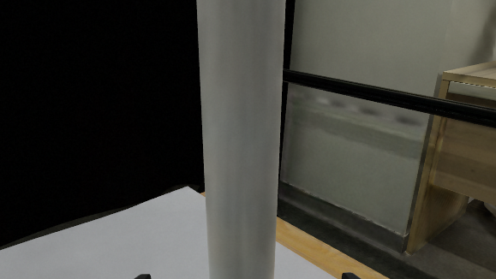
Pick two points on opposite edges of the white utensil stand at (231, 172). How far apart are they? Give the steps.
Physical size ≈ 1.8 cm
Edges: (203, 172), (278, 172)
Apparent size = 278 - 203 = 75 px
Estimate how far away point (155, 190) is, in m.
1.98
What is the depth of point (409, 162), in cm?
147.6
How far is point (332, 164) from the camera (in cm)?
175.8
